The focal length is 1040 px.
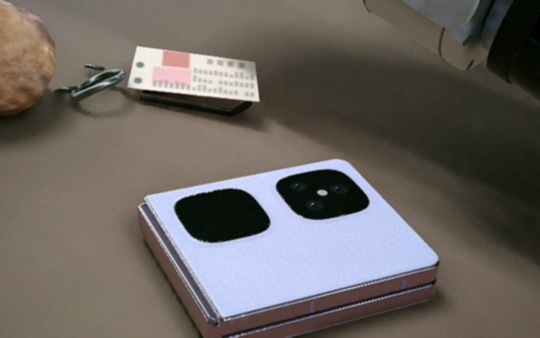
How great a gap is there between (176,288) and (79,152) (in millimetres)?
107

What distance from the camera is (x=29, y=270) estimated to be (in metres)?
0.366

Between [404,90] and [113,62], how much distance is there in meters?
0.142

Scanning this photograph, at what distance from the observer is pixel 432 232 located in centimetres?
40.1

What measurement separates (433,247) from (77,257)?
0.434 ft

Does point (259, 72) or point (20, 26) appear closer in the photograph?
point (20, 26)

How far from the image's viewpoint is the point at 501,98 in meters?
0.500

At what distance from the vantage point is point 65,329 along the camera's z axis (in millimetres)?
341

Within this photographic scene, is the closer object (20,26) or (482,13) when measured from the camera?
(482,13)

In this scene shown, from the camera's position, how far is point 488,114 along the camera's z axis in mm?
485

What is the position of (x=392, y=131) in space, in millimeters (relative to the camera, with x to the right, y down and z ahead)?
(55, -17, 466)

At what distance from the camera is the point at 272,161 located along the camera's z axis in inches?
17.25

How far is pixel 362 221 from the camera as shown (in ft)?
1.228

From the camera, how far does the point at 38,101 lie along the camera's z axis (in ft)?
1.543

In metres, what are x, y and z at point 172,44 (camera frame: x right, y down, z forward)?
(-0.050, -0.063, 0.530)

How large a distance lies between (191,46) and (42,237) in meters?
0.176

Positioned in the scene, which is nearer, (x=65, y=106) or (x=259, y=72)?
(x=65, y=106)

